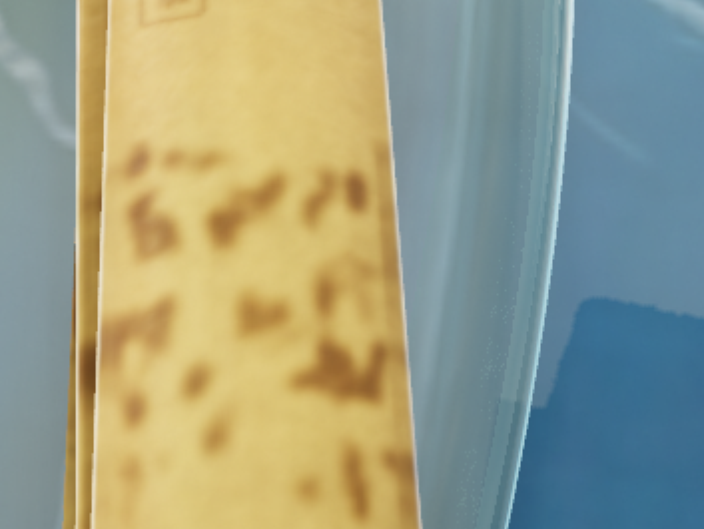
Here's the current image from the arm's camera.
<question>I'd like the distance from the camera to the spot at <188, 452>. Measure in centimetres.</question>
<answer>13.2 cm</answer>
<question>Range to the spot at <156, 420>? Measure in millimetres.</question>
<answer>134 mm</answer>
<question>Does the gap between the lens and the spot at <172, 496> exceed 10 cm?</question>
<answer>Yes</answer>
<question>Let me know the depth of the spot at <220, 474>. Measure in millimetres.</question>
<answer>130 mm</answer>
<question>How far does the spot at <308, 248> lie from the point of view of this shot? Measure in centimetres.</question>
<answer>14.2 cm</answer>
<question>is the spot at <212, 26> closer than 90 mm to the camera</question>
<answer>No</answer>
